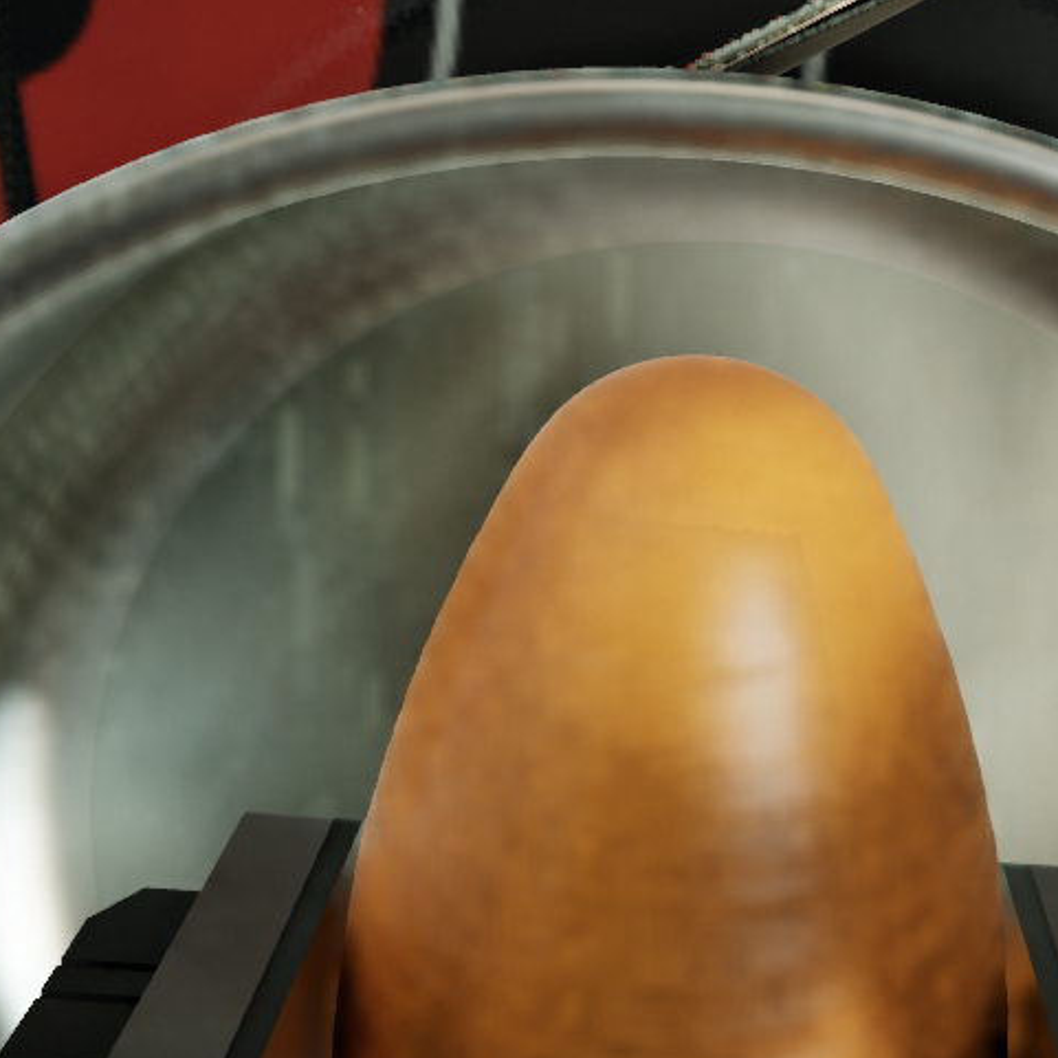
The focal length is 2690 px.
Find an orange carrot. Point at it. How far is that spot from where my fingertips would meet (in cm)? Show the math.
Where the fingertips would meet: at (671, 1039), depth ≈ 15.1 cm
Orange carrot: at (720, 918), depth ≈ 12.0 cm
Ahead = object depth - fingertip depth = 12.0 - 15.1 = -3.1 cm
Right of the fingertips ≈ 0.3 cm
Down from the fingertips ≈ -1.1 cm
Straight-line distance = sqrt(ahead^2 + right^2 + down^2) = sqrt((-3.1)^2 + 0.3^2 + (-1.1)^2) = 3.3 cm
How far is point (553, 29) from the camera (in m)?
0.169
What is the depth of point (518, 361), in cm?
17.5
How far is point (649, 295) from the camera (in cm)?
17.3
